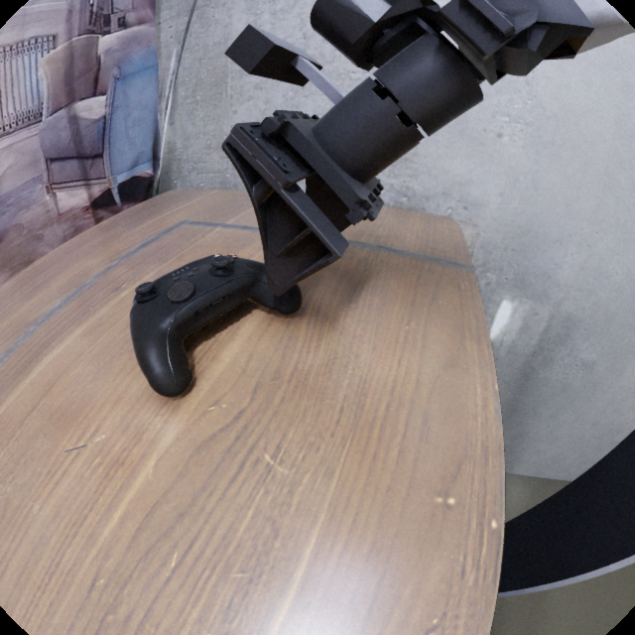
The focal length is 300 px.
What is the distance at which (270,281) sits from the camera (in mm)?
222

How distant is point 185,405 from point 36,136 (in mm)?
600

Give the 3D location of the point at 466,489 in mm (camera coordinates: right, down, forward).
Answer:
(90, 104, 142)

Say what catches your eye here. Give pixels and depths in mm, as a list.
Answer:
- black controller [169,310]: 200 mm

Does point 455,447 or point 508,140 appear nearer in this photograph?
point 455,447

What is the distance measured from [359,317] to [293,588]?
0.732ft

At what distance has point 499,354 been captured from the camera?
0.66 m

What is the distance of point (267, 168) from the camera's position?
149 mm

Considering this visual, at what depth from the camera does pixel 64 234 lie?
1.491 ft

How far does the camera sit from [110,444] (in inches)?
6.06

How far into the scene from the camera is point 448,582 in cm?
9.8

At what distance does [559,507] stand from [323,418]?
1.328ft

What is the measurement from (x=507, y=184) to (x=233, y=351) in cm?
56.2

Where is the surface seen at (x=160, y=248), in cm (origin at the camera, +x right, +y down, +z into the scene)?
(-23.4, -10.3, 38.9)

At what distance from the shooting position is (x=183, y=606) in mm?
85

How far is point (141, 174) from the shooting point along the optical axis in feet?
1.87

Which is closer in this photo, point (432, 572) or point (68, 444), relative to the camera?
point (432, 572)

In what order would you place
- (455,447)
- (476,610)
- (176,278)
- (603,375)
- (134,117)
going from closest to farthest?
(476,610), (455,447), (176,278), (134,117), (603,375)
